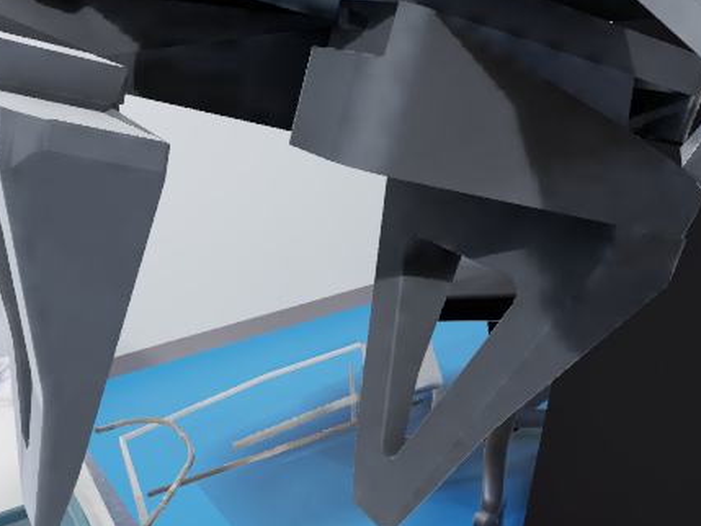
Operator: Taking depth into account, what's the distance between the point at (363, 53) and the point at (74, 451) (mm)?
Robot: 73 mm
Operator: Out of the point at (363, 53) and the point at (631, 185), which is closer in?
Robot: the point at (363, 53)
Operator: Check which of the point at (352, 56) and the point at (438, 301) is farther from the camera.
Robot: the point at (438, 301)
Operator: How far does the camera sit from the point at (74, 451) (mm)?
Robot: 130 mm
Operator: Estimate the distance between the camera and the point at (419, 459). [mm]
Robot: 174 mm
